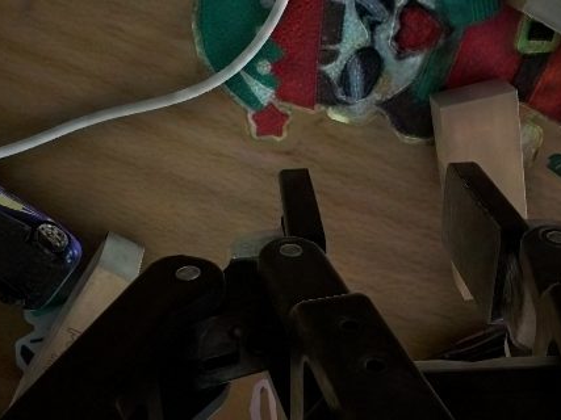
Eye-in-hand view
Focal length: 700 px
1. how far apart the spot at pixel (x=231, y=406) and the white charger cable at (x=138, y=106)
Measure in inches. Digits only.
5
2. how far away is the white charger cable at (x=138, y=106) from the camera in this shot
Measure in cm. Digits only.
23
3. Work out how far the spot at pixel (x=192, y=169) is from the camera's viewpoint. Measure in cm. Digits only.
25
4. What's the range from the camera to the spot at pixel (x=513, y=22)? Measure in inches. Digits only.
9
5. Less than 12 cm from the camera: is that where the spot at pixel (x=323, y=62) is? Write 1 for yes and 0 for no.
0
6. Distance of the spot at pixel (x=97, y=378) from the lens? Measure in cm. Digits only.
9
